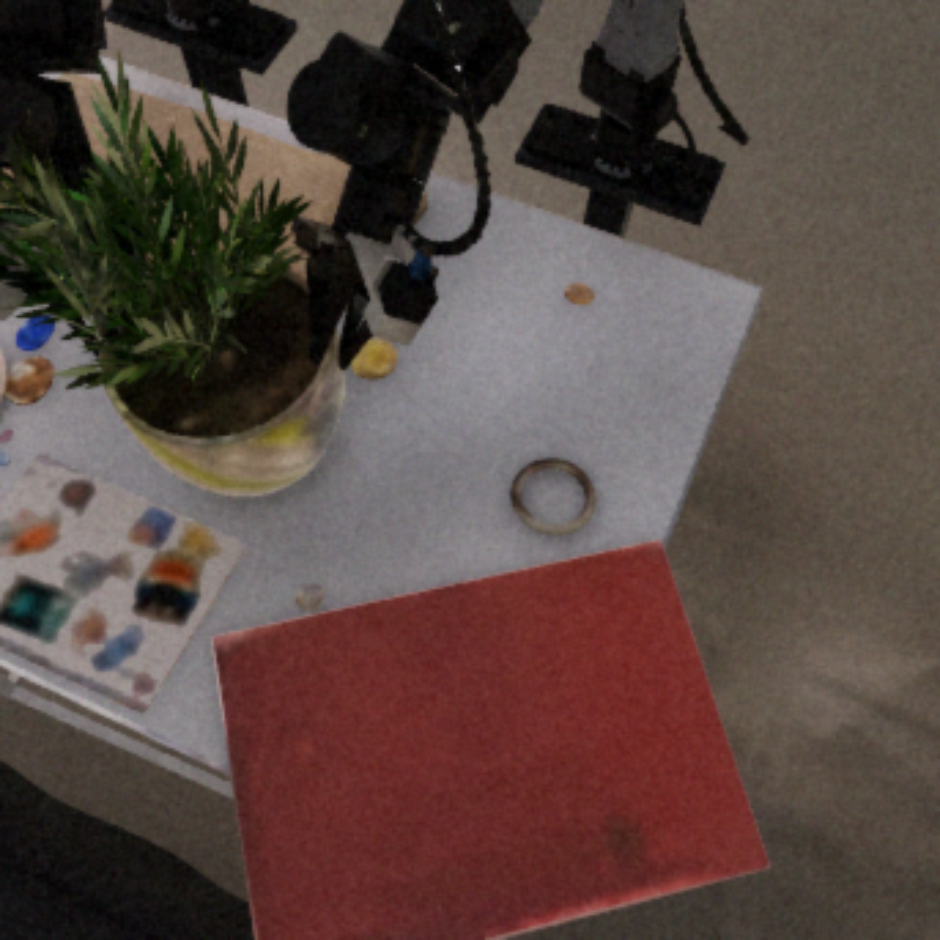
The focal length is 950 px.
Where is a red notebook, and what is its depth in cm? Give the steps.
Position in the image: (530, 801)
Edges: (235, 813), (717, 709)
Size in the image = √((717 - 235)² + (813 - 709)²) = 493 px
Physical size ≈ 37.4 cm
Depth = focal length · physical size / size in the image = 950 · 37.4 / 493 = 72.1 cm
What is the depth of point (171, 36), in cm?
109.8
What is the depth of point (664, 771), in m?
0.722
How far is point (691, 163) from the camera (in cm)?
97.7
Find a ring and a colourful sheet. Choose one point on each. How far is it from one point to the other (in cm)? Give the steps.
Ring: pixel (519, 486), depth ≈ 83.2 cm
Colourful sheet: pixel (116, 628), depth ≈ 77.7 cm
Gap in the image plane ≈ 35.0 cm
Depth gap = 83.2 - 77.7 = 5.5 cm
Straight-line distance = √(gap in the image plane² + depth gap²) = √(35.0² + 5.5²) = 35.4 cm
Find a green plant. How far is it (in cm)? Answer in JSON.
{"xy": [248, 420], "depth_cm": 71.7}
